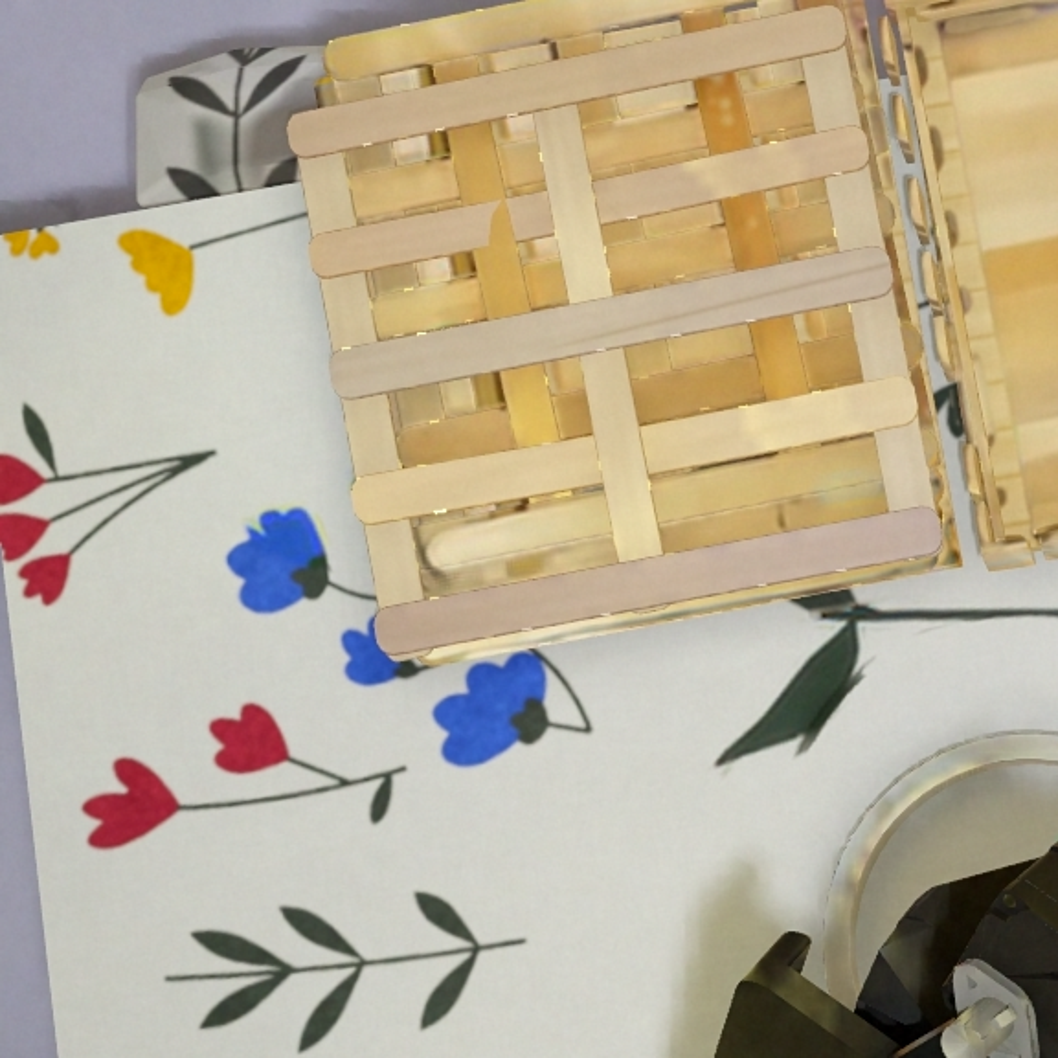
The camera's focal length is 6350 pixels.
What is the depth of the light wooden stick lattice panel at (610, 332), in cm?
126.8
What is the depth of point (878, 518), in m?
1.253
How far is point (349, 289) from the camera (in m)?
1.269
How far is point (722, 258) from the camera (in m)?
1.267
